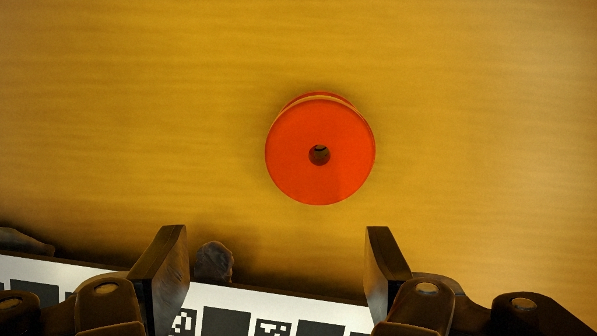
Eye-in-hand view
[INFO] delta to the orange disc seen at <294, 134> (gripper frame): right by 0.6 cm / up by 3.4 cm / forward by 1.9 cm
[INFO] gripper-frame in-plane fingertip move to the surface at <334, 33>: right by 2.1 cm / up by 6.7 cm
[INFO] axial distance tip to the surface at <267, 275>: 5.8 cm
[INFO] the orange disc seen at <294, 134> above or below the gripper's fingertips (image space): above
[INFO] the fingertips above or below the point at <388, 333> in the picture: above
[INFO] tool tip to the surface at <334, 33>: 9.0 cm
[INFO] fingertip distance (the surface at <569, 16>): 14.6 cm
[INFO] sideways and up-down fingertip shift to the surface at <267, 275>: left by 0.7 cm / down by 4.0 cm
